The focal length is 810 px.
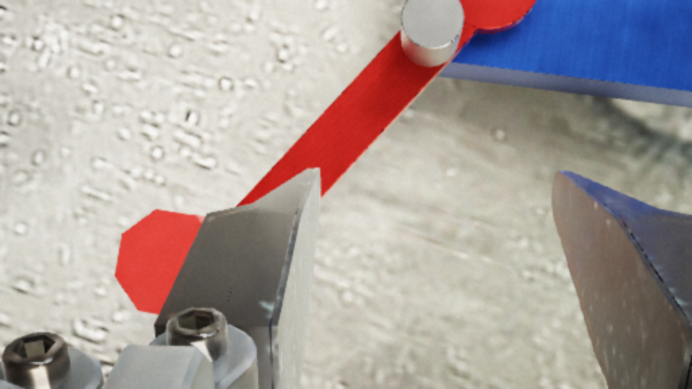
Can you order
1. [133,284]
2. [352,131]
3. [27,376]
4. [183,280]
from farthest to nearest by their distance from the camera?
[352,131]
[133,284]
[183,280]
[27,376]

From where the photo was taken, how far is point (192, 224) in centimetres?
17.0

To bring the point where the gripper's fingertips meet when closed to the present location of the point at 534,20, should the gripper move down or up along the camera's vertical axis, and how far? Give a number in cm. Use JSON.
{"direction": "up", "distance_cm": 4.8}

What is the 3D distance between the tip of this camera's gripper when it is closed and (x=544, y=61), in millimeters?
108

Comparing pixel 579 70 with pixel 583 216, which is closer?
pixel 583 216

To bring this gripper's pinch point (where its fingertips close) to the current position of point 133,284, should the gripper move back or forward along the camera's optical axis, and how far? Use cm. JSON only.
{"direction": "forward", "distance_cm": 3.5}

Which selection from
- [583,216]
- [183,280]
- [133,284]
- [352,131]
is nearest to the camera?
[183,280]

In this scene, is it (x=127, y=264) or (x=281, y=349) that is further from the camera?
(x=127, y=264)

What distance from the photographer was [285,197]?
11.0 centimetres

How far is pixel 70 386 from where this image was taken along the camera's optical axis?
0.07 m

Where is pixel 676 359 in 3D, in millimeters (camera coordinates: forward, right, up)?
(79, 32, -16)

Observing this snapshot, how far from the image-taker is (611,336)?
10.0cm

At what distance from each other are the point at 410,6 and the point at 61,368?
0.16 metres

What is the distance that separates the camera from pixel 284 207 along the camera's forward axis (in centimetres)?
10.4

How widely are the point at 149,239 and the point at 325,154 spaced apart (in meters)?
0.07

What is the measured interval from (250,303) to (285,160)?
0.481 feet

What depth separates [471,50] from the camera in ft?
0.75

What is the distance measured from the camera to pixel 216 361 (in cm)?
6.9

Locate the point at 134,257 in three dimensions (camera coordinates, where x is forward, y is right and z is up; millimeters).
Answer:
(171, -45, -13)

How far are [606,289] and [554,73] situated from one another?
0.14 m

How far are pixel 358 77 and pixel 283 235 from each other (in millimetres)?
136

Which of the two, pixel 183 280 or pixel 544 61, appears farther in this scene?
pixel 544 61

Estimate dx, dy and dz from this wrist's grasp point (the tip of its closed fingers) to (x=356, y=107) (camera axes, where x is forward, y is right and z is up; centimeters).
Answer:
(9.0, -1.2, 2.3)

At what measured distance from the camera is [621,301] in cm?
9.7

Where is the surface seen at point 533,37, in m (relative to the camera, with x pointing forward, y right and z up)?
(0.229, 0.053, 0.045)

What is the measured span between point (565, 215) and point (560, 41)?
116mm

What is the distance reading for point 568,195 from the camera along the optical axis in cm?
12.4
